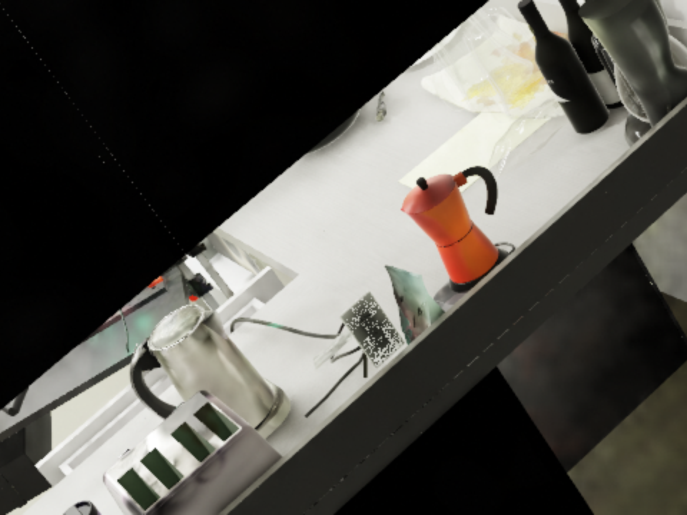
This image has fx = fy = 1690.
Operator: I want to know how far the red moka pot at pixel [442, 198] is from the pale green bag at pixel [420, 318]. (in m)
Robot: 0.21 meters
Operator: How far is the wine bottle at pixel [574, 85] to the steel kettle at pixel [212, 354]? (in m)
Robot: 0.86 meters
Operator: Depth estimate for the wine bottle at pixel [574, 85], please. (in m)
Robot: 3.17 meters
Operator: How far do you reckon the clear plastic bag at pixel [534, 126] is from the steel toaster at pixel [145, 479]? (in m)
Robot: 1.06 meters
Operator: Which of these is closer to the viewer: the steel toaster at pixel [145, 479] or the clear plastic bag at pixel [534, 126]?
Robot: The steel toaster
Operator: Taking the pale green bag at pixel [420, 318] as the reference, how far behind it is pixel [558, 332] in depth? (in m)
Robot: 0.86 meters
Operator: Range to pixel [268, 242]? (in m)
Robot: 3.60 meters
